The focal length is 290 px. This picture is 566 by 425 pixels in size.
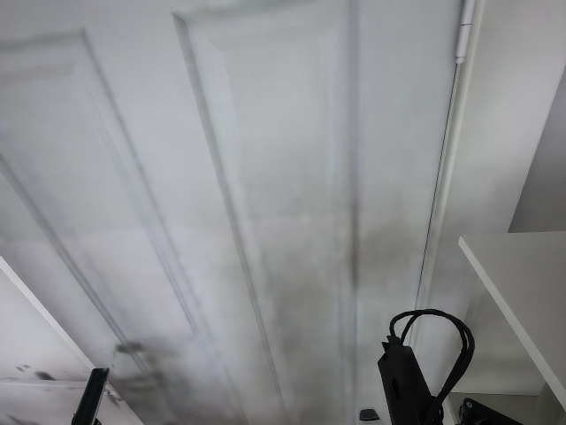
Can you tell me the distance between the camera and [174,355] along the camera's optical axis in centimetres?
69.7

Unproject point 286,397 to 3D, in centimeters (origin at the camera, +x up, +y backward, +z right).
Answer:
(-51.9, -80.6, 0.9)

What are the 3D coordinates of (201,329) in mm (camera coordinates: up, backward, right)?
(-265, -647, -185)

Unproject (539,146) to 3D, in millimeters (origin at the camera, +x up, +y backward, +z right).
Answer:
(92, -402, 359)

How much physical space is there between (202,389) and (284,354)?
0.277 metres

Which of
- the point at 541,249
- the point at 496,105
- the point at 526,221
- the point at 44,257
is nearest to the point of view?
the point at 541,249

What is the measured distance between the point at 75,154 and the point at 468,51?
0.542 meters

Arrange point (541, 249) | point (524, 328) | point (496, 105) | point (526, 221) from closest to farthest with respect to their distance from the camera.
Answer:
point (524, 328)
point (541, 249)
point (496, 105)
point (526, 221)

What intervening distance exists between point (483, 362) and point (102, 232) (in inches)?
23.97

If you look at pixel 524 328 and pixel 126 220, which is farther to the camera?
pixel 126 220

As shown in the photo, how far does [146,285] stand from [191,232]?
0.580ft

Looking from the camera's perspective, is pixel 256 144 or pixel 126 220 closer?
pixel 256 144

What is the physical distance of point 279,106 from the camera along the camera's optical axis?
1.268ft

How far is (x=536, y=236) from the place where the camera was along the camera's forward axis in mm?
284

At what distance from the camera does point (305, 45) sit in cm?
34.8

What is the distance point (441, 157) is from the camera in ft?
1.372

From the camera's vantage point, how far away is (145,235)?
50.4 cm

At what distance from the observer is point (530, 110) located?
0.358 m

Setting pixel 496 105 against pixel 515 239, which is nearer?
pixel 515 239

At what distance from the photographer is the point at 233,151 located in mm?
424

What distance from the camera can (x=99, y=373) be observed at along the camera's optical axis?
616 millimetres

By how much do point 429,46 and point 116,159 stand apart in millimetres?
451

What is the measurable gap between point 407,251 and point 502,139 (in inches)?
8.74
